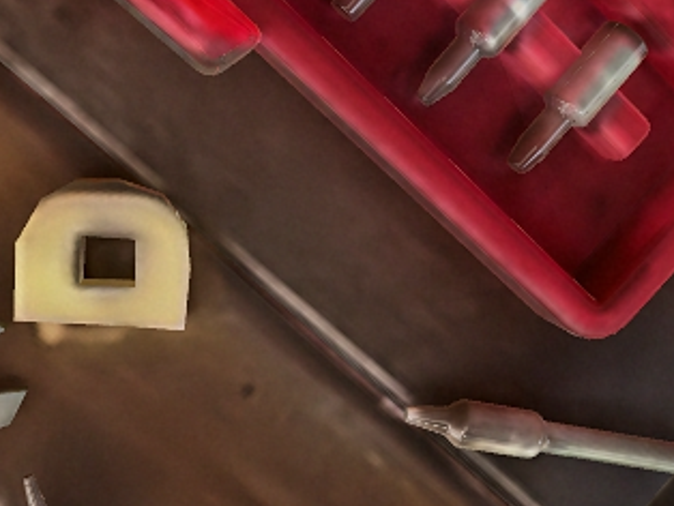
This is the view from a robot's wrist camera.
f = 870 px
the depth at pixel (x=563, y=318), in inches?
6.9 inches
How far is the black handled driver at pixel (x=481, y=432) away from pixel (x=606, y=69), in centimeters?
7.8 centimeters
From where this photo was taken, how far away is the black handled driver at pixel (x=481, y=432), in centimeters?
18.6 centimeters
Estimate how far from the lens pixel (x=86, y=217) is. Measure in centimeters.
16.7 centimeters
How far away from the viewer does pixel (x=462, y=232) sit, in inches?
6.7 inches
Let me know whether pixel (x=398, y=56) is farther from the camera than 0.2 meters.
nope
